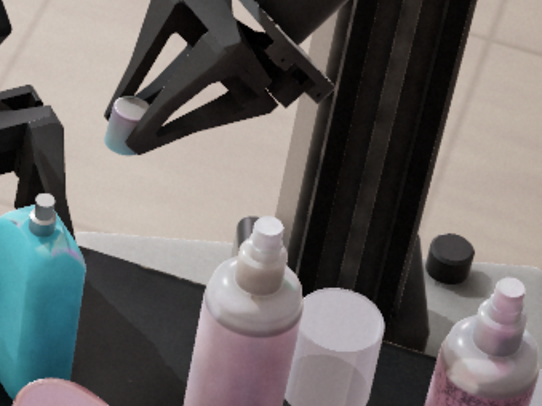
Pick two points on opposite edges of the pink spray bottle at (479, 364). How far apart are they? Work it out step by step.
Physical size ~ 5.1 cm
Opposite edges: (439, 353), (537, 380)
Apparent size = sqrt((537 - 439)**2 + (380 - 353)**2) = 102 px
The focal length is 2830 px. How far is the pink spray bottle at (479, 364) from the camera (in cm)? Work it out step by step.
Depth = focal length * physical size / apparent size = 2830 * 5.1 / 102 = 141.5 cm
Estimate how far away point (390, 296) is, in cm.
231.2
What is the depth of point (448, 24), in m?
2.108
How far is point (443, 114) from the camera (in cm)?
219.2
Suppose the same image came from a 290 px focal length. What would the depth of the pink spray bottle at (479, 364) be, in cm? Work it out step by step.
Depth = focal length * physical size / apparent size = 290 * 5.1 / 102 = 14.5 cm
